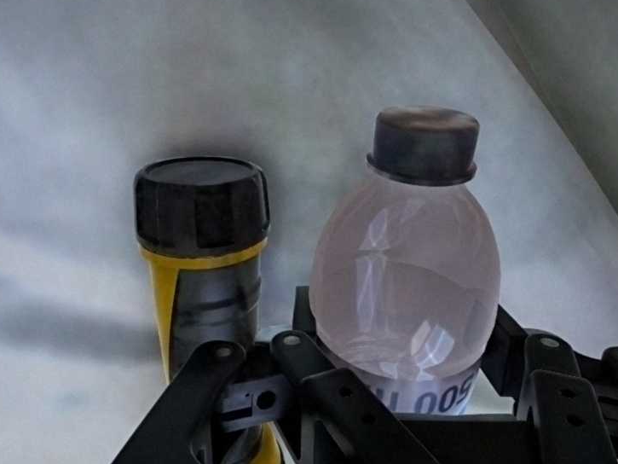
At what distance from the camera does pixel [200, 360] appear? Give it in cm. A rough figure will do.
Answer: 11
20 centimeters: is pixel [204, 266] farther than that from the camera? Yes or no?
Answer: No.
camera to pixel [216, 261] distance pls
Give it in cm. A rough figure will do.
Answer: 15
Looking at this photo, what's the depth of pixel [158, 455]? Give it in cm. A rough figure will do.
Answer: 8
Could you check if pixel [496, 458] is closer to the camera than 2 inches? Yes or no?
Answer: No.
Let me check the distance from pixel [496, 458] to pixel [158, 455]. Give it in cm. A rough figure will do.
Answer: 7
